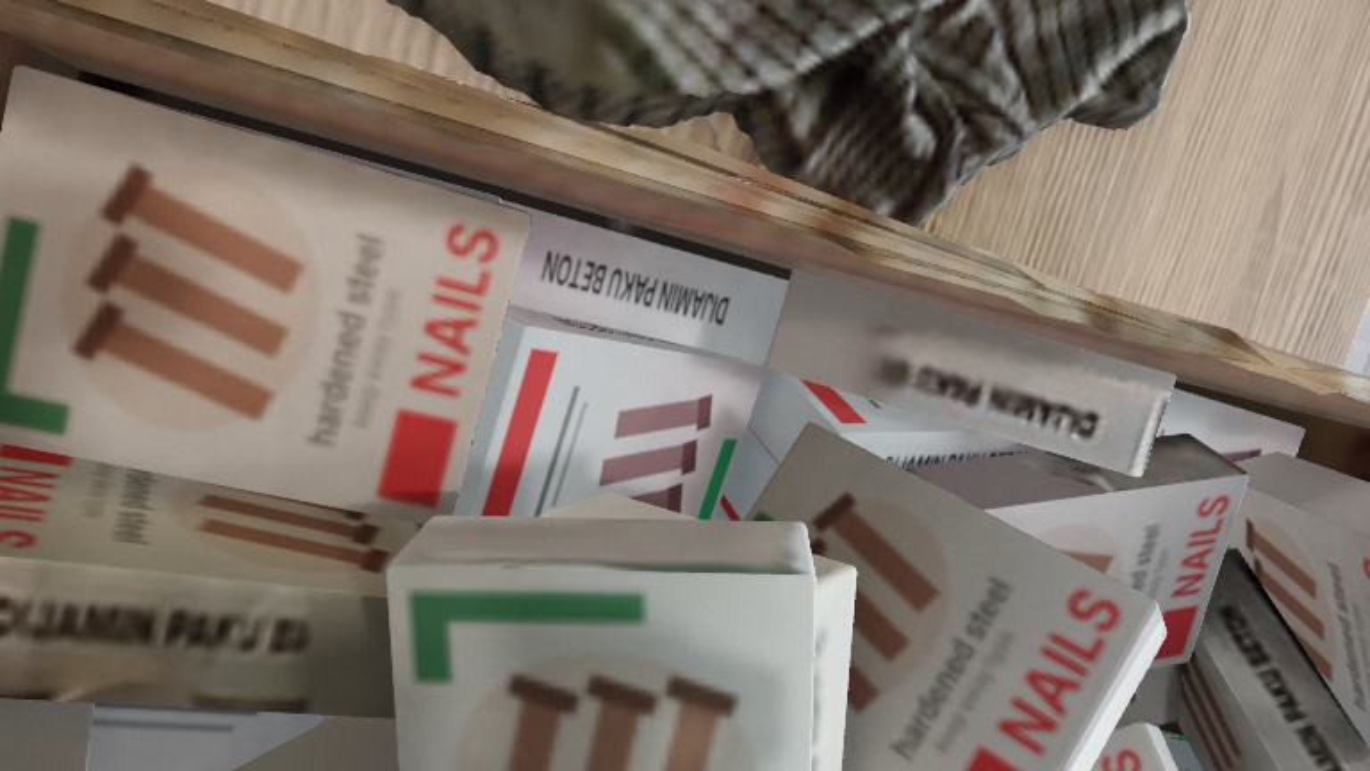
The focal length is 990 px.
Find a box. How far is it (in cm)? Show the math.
Position in the image: (323, 388)
Opposite edges: (183, 478), (274, 137)
Size in the image = sqrt((274 - 183)**2 + (478 - 137)**2) = 353 px
Actual size ~ 6.7 cm
Distance from the camera = focal length * actual size / size in the image = 990 * 6.7 / 353 = 18.8 cm
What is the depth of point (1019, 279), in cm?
13.7
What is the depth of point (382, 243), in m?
0.19
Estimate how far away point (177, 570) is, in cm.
16.6
